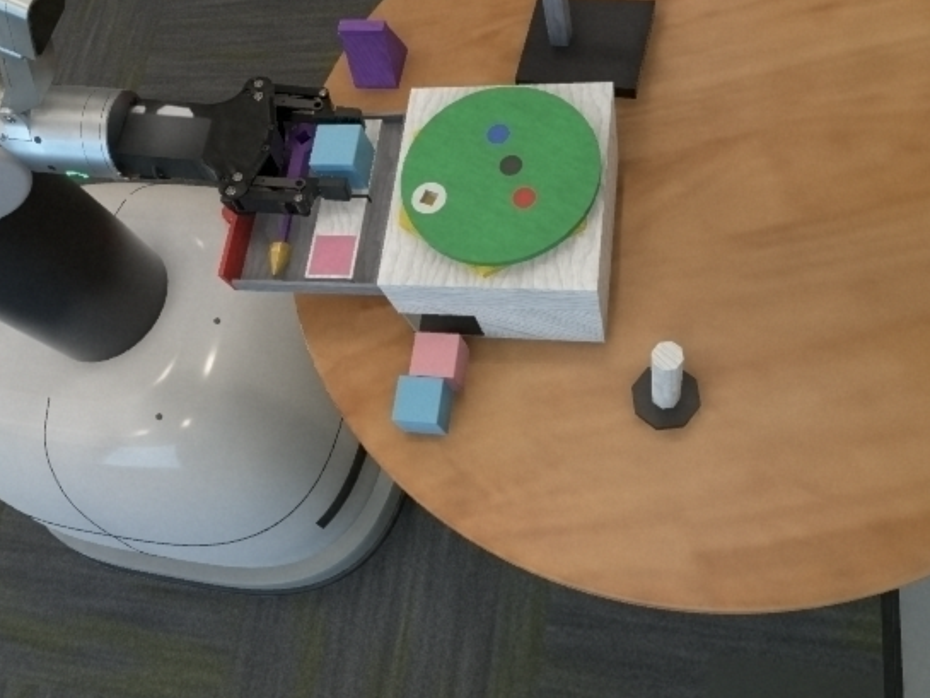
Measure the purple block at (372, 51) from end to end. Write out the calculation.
Actual size ≈ 5.4 cm
Edges: (372, 20), (372, 88)
Size in pixels = 88 - 20 = 68 px
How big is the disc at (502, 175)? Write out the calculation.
Actual size ≈ 12.0 cm
Edges: (410, 221), (593, 130)
Size in pixels = √((593 - 410)² + (221 - 130)²) = 204 px
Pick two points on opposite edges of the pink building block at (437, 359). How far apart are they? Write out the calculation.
Actual size ≈ 3.7 cm
Edges: (413, 356), (467, 364)
Size in pixels = √((467 - 413)² + (364 - 356)²) = 55 px
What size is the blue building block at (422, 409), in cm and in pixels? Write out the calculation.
Actual size ≈ 3.8 cm
Edges: (420, 433), (426, 377)
Size in pixels = √((426 - 420)² + (433 - 377)²) = 56 px
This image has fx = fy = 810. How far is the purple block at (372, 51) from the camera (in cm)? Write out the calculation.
Depth = focal length × actual size / size in pixels = 810 × 5.4 / 68 = 64.3 cm
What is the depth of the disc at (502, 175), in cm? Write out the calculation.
Depth = focal length × actual size / size in pixels = 810 × 12.0 / 204 = 47.6 cm
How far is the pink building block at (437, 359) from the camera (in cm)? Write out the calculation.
Depth = focal length × actual size / size in pixels = 810 × 3.7 / 55 = 54.5 cm
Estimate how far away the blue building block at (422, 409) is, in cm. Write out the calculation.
Depth = focal length × actual size / size in pixels = 810 × 3.8 / 56 = 55.0 cm
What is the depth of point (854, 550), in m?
0.452
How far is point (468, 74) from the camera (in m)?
0.625
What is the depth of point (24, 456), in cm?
99.0
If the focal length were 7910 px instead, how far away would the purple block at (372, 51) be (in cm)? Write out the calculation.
Depth = focal length × actual size / size in pixels = 7910 × 5.4 / 68 = 628.1 cm
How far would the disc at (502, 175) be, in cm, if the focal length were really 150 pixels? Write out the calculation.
Depth = focal length × actual size / size in pixels = 150 × 12.0 / 204 = 8.8 cm
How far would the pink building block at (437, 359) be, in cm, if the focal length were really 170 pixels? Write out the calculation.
Depth = focal length × actual size / size in pixels = 170 × 3.7 / 55 = 11.4 cm
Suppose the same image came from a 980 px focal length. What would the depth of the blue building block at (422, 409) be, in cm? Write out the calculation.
Depth = focal length × actual size / size in pixels = 980 × 3.8 / 56 = 66.5 cm
